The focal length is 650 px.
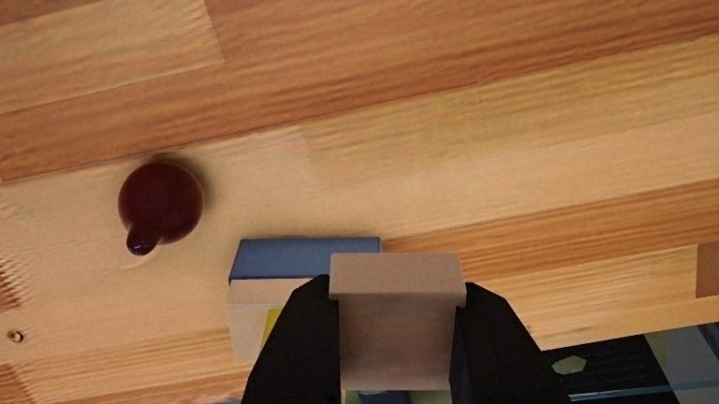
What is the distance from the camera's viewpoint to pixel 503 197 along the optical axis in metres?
0.266

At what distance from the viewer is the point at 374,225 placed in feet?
0.899

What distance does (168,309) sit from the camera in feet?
0.981

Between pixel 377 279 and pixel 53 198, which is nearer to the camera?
pixel 377 279

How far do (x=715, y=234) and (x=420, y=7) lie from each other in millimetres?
159

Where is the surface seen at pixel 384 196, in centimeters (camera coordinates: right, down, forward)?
(1.0, -0.2, 26.7)

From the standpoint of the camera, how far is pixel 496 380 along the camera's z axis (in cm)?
11.9

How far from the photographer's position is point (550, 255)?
281mm

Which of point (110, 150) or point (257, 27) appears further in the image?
point (110, 150)

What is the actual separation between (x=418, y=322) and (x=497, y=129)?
128 mm

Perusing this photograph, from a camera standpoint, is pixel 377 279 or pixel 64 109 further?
pixel 64 109

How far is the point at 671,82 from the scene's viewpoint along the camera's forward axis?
24.0 centimetres

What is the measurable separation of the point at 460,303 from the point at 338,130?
12.7cm

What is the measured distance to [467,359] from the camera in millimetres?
124

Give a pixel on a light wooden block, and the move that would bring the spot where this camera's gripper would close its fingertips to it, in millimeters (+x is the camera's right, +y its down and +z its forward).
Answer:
[405,309], offset (2, -4, -12)

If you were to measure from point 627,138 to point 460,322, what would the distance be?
0.153m

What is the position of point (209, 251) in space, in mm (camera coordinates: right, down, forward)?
(-65, 21, 282)

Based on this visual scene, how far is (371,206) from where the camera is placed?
26.9 centimetres
